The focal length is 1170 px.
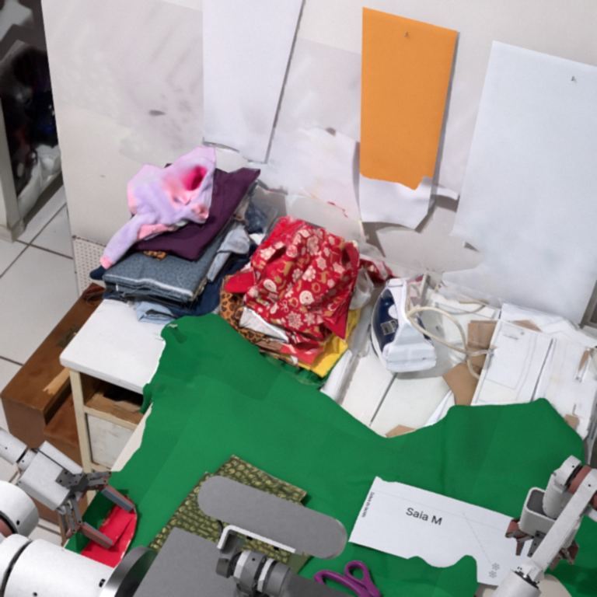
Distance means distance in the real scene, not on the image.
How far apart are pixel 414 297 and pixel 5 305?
156.1 centimetres

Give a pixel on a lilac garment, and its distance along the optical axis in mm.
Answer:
(190,175), 2341 mm

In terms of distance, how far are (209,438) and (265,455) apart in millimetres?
111

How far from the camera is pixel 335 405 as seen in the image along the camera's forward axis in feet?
7.347

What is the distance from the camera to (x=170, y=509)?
6.785 ft

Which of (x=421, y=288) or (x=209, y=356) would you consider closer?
(x=209, y=356)

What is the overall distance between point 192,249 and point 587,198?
79.1cm

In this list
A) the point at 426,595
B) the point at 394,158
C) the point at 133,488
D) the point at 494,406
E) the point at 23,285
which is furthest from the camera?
the point at 23,285

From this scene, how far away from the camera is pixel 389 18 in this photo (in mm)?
2225

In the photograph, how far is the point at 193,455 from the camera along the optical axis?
2.155 meters

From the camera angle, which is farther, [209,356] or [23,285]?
[23,285]

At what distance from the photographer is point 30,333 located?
349.0cm

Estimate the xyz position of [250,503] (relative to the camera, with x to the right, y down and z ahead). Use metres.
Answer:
(-0.049, 0.208, 1.183)

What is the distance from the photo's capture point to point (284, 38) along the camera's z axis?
2.350 m

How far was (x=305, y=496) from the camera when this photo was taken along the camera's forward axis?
2099 millimetres

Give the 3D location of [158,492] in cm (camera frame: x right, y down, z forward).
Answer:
(-25.0, 34.8, 209.3)

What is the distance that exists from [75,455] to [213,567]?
1.411m

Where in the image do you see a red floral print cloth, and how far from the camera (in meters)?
(291, 296), 2.246 meters

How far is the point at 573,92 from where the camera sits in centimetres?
217.0
